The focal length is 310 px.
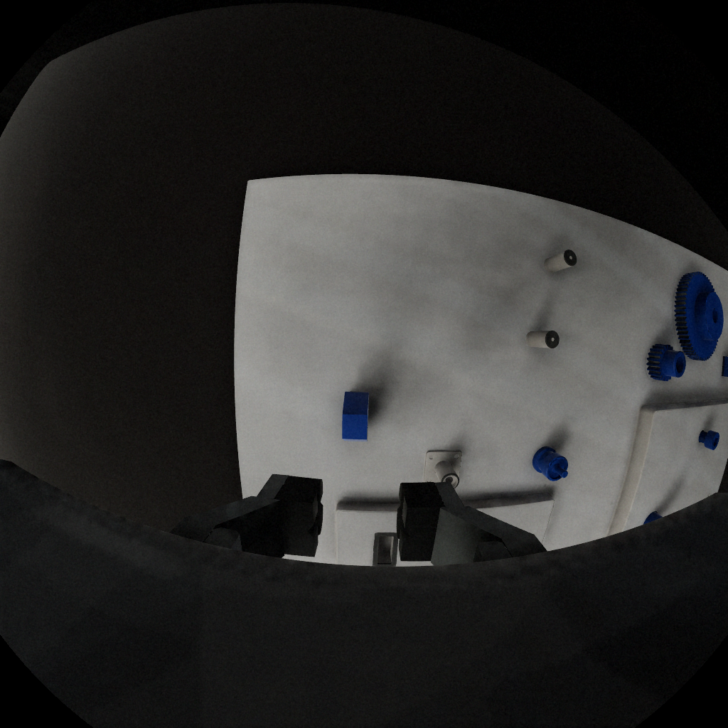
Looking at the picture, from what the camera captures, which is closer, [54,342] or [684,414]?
[684,414]

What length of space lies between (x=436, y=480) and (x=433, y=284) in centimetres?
9.2

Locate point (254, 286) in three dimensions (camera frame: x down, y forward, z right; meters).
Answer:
(-0.036, 0.137, -0.051)

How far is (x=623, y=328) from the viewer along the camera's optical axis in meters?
0.134

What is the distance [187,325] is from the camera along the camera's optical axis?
145 millimetres

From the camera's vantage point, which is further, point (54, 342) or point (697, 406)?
point (54, 342)

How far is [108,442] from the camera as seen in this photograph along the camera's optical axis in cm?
15.3

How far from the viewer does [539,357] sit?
5.39 inches

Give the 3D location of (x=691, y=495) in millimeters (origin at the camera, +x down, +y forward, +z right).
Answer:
(101, 129, 253)

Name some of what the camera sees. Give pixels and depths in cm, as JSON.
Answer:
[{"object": "small blue gear", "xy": [658, 365], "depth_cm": 12.5}, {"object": "small blue block", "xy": [357, 407], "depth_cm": 11.9}, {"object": "large blue gear", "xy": [707, 328], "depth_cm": 11.3}]

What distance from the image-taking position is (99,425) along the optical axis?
152mm

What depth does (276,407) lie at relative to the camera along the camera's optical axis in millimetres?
141

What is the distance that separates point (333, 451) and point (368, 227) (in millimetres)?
105

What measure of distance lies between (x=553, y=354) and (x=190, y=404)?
190 millimetres

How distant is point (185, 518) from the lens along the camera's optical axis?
0.052 meters

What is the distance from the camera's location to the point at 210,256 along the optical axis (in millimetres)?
142

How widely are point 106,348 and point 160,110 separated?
16.8 centimetres
